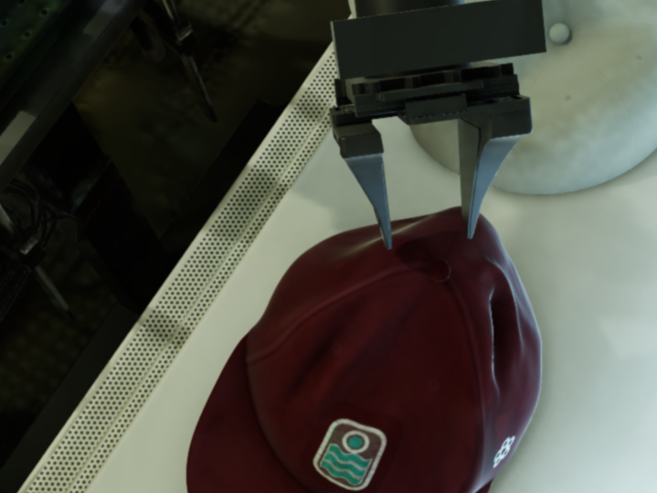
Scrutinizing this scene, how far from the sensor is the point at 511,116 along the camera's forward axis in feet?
1.668

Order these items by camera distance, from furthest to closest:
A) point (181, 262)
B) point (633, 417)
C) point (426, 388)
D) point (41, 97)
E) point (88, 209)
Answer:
point (88, 209) > point (181, 262) > point (41, 97) > point (633, 417) > point (426, 388)

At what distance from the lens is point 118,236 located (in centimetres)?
128.7

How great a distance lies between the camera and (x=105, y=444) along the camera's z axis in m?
0.915

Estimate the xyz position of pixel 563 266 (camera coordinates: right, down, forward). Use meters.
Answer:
(0.168, 0.014, 0.759)

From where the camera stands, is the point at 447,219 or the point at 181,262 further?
the point at 181,262

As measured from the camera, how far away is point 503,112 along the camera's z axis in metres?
0.508

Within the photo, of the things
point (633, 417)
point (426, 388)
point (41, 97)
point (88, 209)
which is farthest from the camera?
point (88, 209)

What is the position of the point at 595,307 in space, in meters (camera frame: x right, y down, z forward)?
(0.188, 0.043, 0.745)

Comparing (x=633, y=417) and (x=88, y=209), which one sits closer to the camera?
(x=633, y=417)

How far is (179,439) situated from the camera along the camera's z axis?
29.00 inches

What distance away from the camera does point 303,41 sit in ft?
5.824

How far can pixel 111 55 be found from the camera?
5.905 ft

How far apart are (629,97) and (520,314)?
7.53 inches

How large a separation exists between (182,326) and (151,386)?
60mm

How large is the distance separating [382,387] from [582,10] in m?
0.338

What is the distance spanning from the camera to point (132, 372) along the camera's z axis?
0.938 m

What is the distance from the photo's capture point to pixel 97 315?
162.1 cm

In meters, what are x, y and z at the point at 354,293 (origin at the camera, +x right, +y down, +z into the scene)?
(0.015, 0.027, 0.619)

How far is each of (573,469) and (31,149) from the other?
51.7 cm

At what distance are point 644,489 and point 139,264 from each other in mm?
829

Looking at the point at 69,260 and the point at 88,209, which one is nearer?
the point at 88,209

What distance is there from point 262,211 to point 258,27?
879 millimetres
